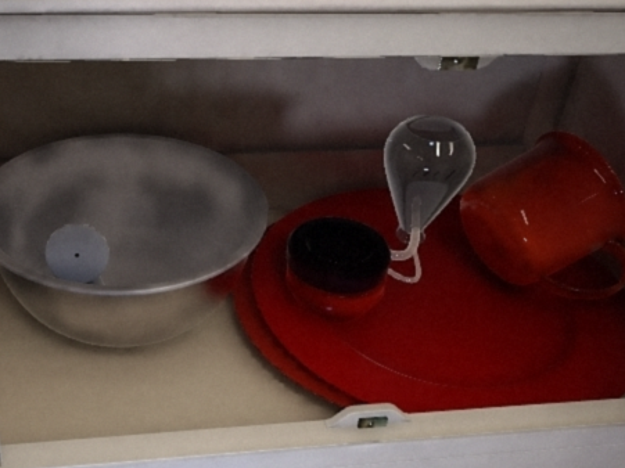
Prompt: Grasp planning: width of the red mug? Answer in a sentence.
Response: The real width of the red mug is roughly 96 millimetres.

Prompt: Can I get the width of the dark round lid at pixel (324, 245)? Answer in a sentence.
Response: The dark round lid at pixel (324, 245) has a width of 65 millimetres.

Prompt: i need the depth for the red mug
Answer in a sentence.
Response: The estimated depth of the red mug from the camera is 509 millimetres.

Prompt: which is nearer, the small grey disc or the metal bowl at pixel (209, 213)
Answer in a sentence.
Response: Comparing the small grey disc and the metal bowl at pixel (209, 213), the smaller distance from the camera belongs to the small grey disc.

